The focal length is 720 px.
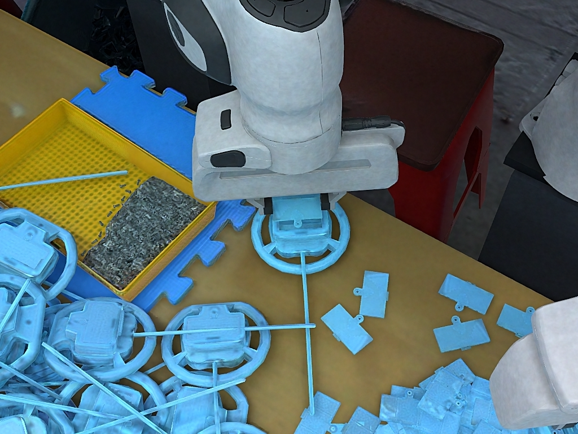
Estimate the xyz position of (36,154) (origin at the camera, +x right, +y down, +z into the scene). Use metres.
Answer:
(-0.299, -0.074, 0.859)

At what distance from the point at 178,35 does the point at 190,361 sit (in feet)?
0.996

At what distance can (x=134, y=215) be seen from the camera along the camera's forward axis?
0.804 m

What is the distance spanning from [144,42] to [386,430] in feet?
2.367

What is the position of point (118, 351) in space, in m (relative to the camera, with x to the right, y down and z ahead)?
(-0.159, 0.126, 0.678)

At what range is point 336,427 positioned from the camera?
2.259 ft

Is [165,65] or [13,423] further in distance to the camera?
[165,65]

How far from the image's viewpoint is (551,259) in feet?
3.016

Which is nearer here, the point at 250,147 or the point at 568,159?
the point at 250,147

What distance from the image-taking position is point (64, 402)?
0.654 metres

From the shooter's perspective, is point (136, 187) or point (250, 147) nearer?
point (250, 147)

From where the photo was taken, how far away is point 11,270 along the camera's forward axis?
709 mm

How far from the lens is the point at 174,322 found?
29.01 inches

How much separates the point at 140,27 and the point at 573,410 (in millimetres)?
883

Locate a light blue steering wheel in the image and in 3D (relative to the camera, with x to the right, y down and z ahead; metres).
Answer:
(219, 343), at (-0.067, 0.122, 0.698)

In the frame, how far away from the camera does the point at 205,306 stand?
0.752 m

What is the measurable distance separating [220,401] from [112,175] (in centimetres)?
29.5

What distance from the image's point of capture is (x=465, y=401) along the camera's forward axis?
696 millimetres

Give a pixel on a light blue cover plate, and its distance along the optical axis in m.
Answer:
(307, 207), 0.765 m
